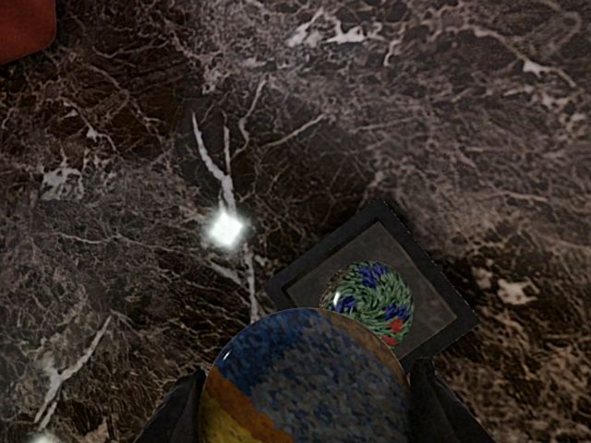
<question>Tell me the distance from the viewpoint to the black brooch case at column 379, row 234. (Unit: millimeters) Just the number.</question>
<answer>223</answer>
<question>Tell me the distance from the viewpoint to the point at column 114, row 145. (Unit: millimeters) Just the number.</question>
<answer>287</answer>
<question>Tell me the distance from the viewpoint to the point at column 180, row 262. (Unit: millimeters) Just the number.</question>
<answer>259</answer>
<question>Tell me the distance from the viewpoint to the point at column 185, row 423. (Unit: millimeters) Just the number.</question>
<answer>85</answer>
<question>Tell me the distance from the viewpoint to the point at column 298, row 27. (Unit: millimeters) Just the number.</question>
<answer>272</answer>
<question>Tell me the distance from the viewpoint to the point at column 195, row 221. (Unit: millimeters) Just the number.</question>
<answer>262</answer>
